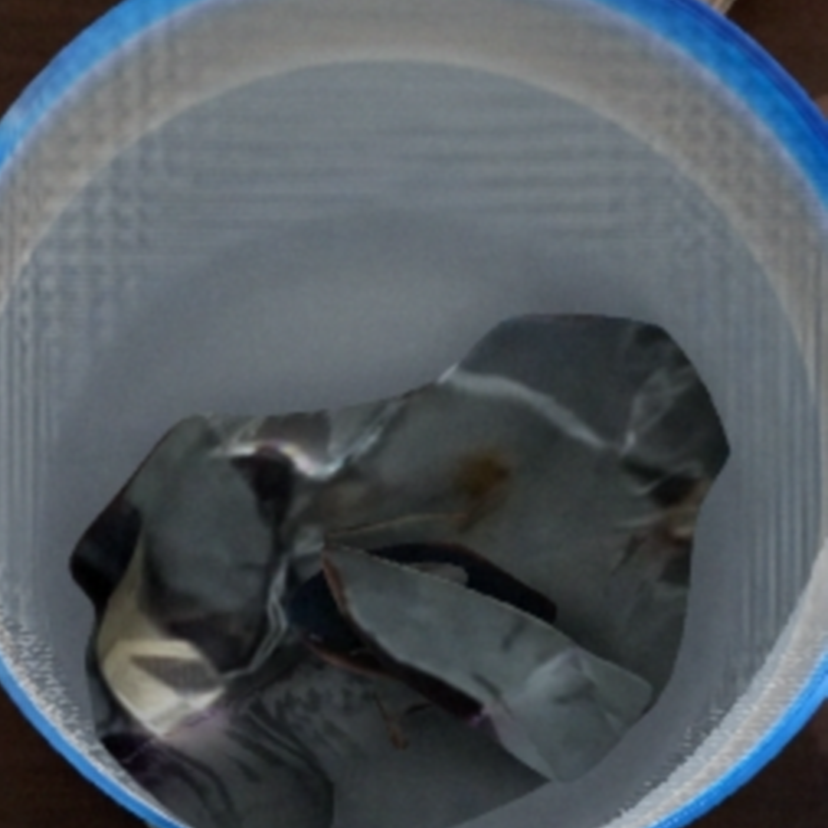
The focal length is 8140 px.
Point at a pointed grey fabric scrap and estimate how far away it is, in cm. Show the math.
Location: (469, 649)
Endpoints: (324, 572), (620, 742)
Span in pixels = √((620 − 324)² + (742 − 572)²) = 341 px
True span ≈ 6.3 cm
Distance = focal length × true span ÷ span in pixels = 8140 × 6.3 ÷ 341 = 150.4 cm
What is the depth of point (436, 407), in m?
1.54
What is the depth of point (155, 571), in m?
1.51
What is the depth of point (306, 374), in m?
1.56
